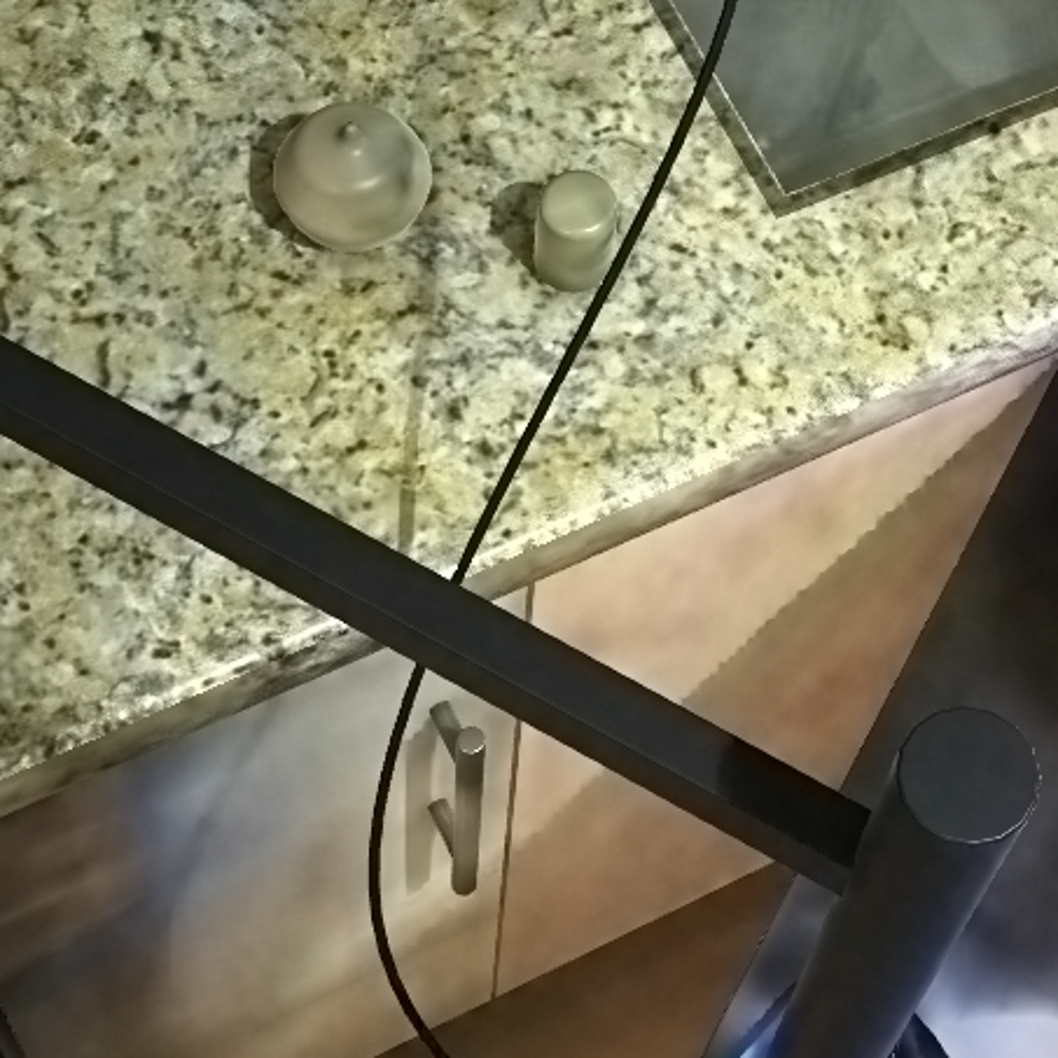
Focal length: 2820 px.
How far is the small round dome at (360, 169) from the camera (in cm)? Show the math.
True size ≈ 5.5 cm
Edges: (292, 221), (413, 131)
Size in the image = sqrt((413 - 292)^2 + (221 - 131)^2) = 151 px
Depth = focal length * true size / size in the image = 2820 * 5.5 / 151 = 102.7 cm
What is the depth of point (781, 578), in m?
1.296
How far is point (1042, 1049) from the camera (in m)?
1.078
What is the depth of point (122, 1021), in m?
1.360
